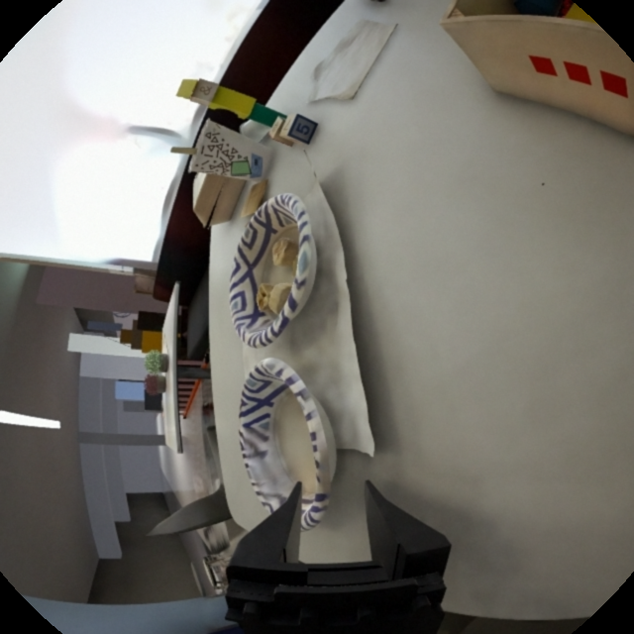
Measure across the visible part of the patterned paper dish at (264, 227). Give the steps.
True size ≈ 14.1 cm
Edges: (254, 347), (293, 194)
Size in the image = √((293 - 254)² + (347 - 194)²) = 158 px
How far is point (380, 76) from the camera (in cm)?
19.5
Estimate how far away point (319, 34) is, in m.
0.32
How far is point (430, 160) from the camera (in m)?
0.15
